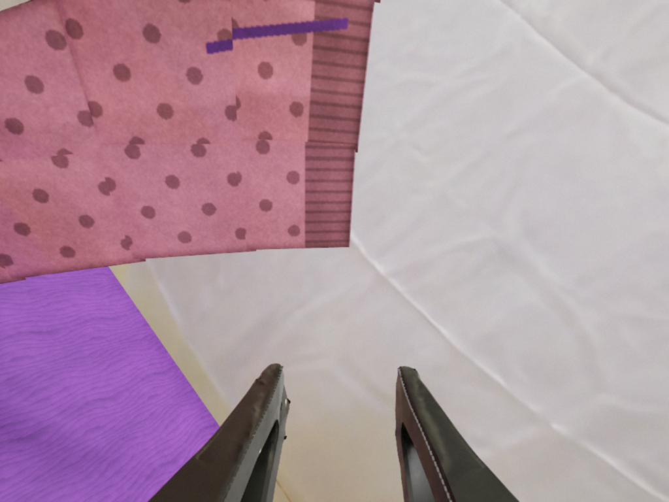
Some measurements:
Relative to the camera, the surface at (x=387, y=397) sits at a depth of 30.9 centimetres.
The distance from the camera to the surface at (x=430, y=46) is 29.5 centimetres.
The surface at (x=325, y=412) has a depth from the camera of 33.8 centimetres.
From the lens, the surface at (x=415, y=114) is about 29.8 centimetres away.
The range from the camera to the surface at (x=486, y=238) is 28.0 centimetres.
